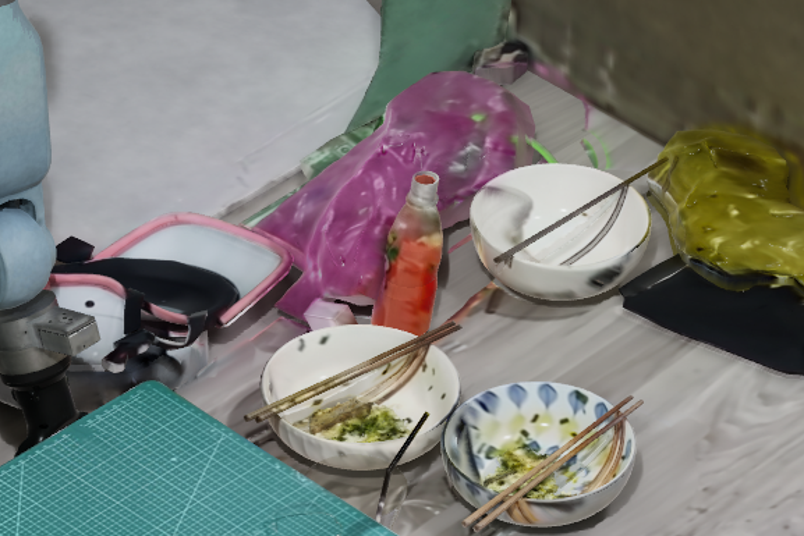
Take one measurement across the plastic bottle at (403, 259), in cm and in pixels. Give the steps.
True size ~ 5.6 cm
Opposite edges: (384, 256), (438, 267)
Size in pixels = sqrt((438 - 384)**2 + (267 - 256)**2) = 55 px
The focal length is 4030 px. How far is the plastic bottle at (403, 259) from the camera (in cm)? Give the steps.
Depth = focal length * true size / size in pixels = 4030 * 5.6 / 55 = 410.3 cm
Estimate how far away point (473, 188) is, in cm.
424.7
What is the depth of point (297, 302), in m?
4.162
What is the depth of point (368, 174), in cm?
420.3
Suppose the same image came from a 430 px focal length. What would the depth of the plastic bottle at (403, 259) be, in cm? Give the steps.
Depth = focal length * true size / size in pixels = 430 * 5.6 / 55 = 43.8 cm
